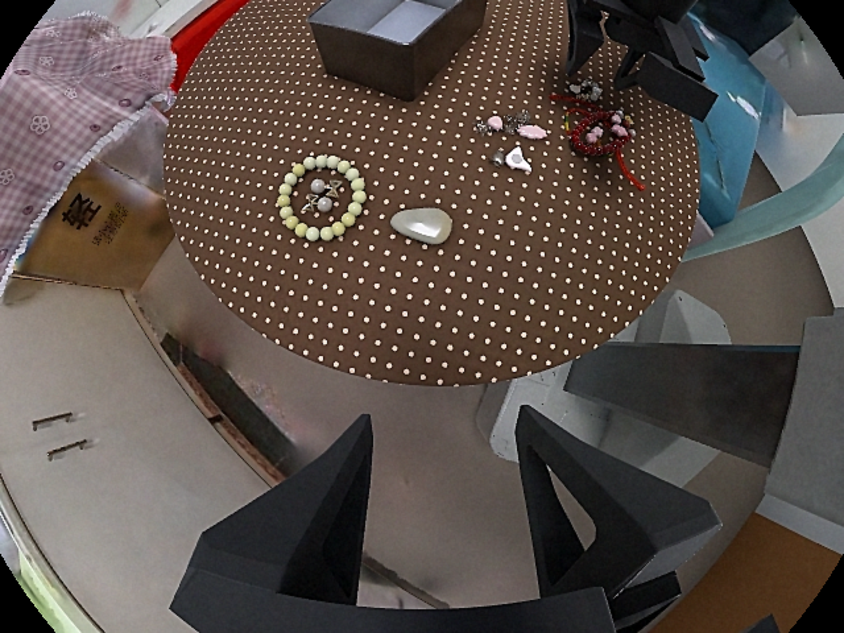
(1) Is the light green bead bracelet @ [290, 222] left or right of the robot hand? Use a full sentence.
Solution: Relative to the gripper, the light green bead bracelet @ [290, 222] is on the left.
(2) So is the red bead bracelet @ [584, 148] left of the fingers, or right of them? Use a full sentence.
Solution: In this image, the red bead bracelet @ [584, 148] sits on the gripper's right.
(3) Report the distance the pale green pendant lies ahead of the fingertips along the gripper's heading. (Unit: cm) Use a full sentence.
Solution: Moving straight along its axis, the tool tip reaches the level of the pale green pendant after 14.5 centimeters.
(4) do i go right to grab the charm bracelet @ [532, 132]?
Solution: Yes
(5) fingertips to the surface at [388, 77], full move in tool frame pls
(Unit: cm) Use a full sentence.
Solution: The displacement from the fingertips to the surface at [388, 77] in the end-effector frame is 3.5 centimeters left, 16.2 centimeters up and 18.6 centimeters forward.
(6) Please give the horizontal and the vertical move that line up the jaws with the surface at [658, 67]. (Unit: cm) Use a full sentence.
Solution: Aligning the claw with the surface at [658, 67] in the tool frame takes 11.6 centimeters right and 15.6 centimeters up.
